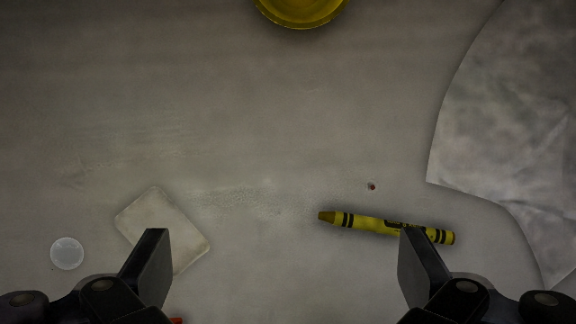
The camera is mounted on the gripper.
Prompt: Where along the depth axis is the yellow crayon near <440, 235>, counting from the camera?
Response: About 30.9 centimetres.

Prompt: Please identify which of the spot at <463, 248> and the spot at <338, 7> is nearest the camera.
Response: The spot at <338, 7>.

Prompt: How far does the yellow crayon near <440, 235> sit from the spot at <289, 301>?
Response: About 10.7 centimetres.

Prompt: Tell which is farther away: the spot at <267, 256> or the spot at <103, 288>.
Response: The spot at <267, 256>.

